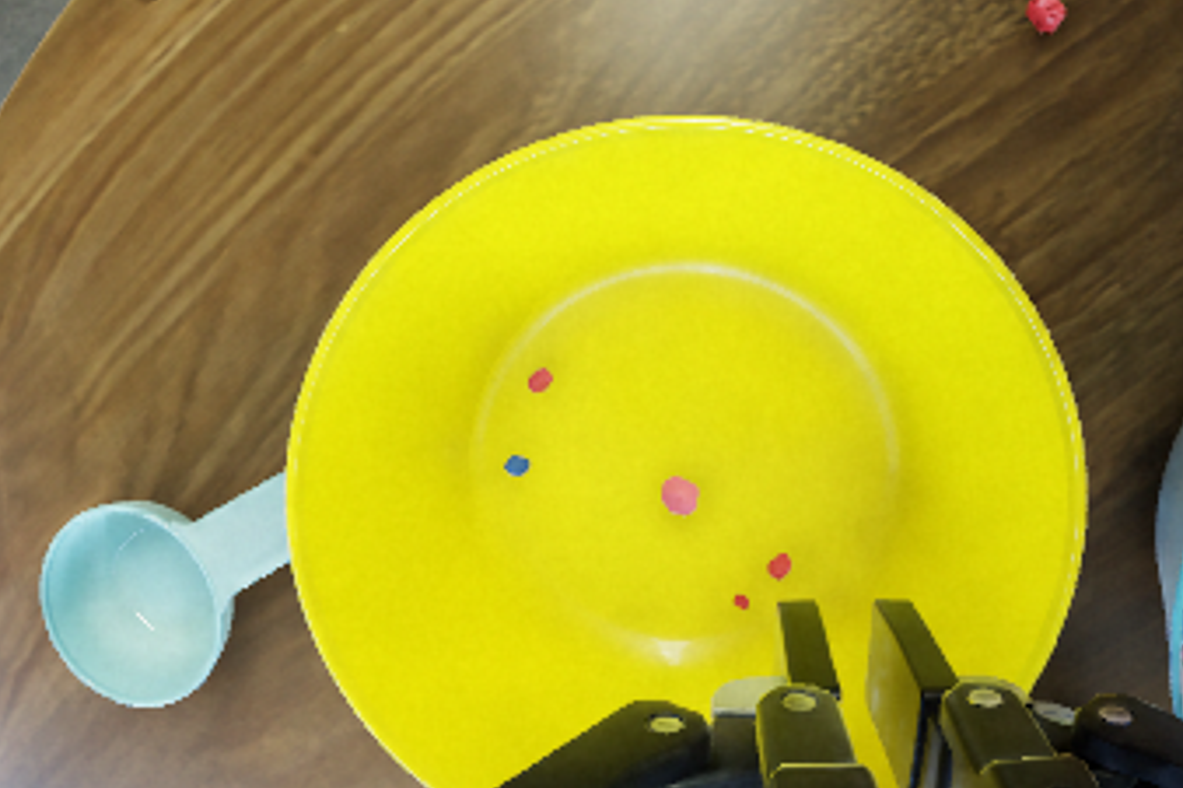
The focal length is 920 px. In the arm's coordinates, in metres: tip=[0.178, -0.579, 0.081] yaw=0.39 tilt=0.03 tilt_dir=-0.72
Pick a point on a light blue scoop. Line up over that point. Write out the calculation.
Light blue scoop: pixel (127, 576)
Spot straight below the gripper: (786, 500)
Offset right in the picture ≈ -0.205 m
Offset up in the picture ≈ -0.026 m
Picture right, in the arm's axes = (cos(yaw), sin(yaw)) = (cos(0.39), sin(0.39)) = (0.925, 0.380)
Picture up, in the arm's axes = (-sin(yaw), cos(yaw)) = (-0.380, 0.925)
Move = offset right * picture right + offset up * picture up = -0.205 * (0.925, 0.380) + (-0.026) * (-0.380, 0.925) = (-0.180, -0.102) m
New position = tip + move = (0.178, -0.579) + (-0.180, -0.102) = (-0.002, -0.681) m
Distance to move = sqrt((-0.180)^2 + (-0.102)^2) = 0.207 m
Lined up already (within 0.02 m)? 0.207 >= 0.02, so no
